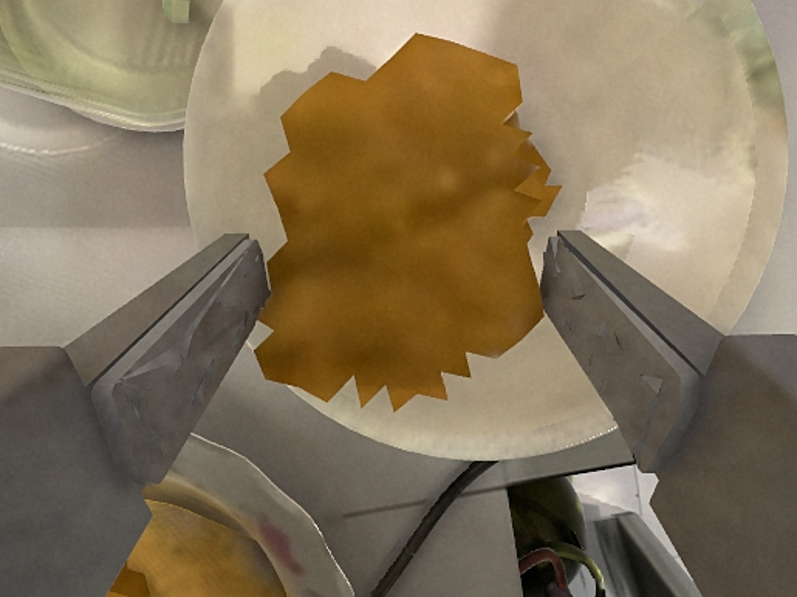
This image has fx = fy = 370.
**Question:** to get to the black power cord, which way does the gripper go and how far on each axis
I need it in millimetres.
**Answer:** 14 mm to the left / 160 mm down / 15 mm forward

